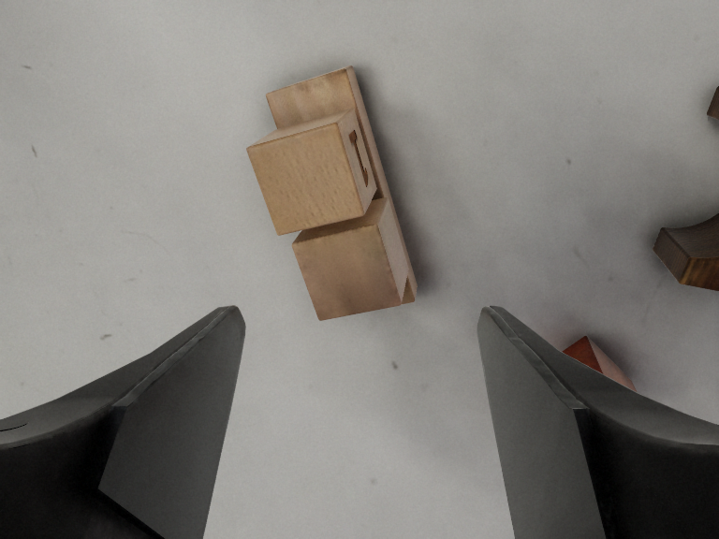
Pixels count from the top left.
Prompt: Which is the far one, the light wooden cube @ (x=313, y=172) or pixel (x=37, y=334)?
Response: pixel (x=37, y=334)

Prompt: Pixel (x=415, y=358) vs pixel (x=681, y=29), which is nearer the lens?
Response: pixel (x=681, y=29)

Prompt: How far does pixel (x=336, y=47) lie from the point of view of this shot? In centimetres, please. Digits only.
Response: 20.3

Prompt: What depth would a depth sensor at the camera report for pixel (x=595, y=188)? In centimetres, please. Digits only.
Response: 20.8

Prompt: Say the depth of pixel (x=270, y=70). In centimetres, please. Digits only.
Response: 21.0

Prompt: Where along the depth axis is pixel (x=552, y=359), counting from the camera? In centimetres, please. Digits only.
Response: 10.7

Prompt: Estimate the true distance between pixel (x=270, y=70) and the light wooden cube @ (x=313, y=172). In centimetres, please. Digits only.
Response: 5.9

